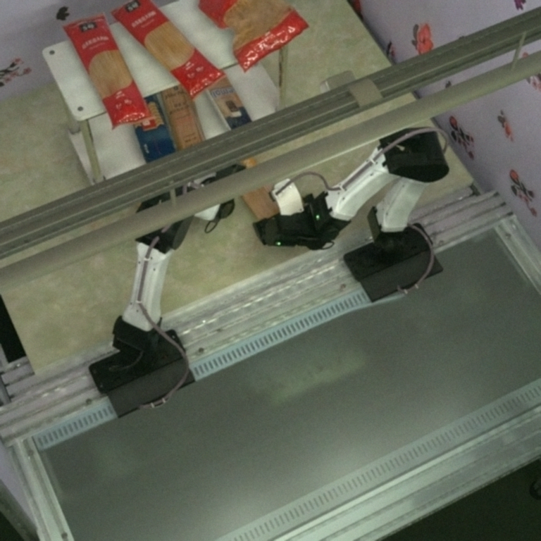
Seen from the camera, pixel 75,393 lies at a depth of 2.14 m.
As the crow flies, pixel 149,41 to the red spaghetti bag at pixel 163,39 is 0.03 m.
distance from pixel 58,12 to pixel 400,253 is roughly 0.96 m
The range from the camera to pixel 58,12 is 2.34 m.
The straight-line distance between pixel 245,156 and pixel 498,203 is 1.26 m.
